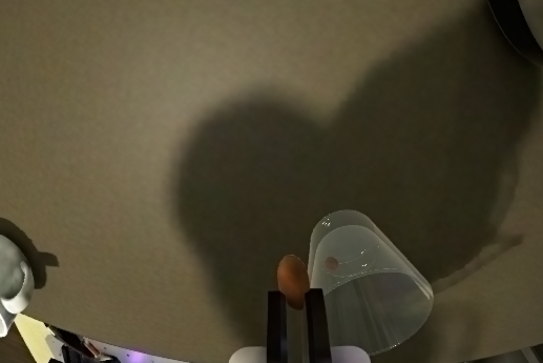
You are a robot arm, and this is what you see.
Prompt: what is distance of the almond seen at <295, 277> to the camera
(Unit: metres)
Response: Its depth is about 0.107 metres.

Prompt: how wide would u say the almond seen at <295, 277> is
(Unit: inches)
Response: I'd estimate 0.4 inches.

